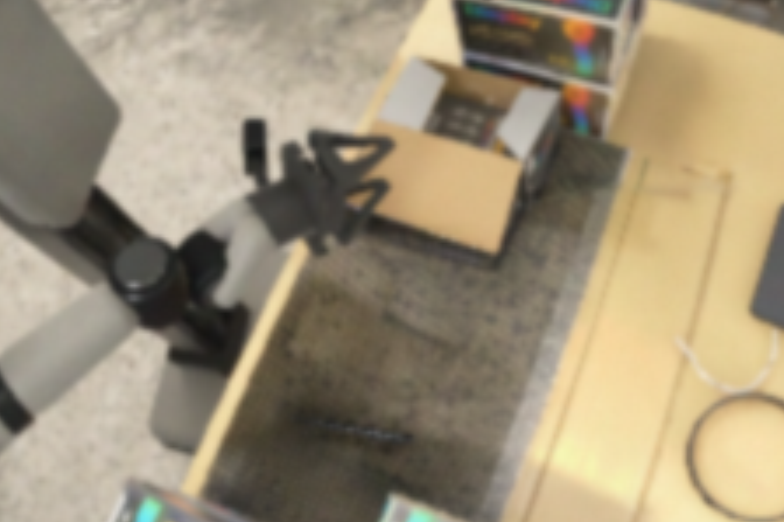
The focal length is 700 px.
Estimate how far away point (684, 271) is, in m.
0.77
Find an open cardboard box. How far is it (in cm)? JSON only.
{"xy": [435, 166], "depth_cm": 73.4}
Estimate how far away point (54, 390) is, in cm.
48.4
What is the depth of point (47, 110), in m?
0.61
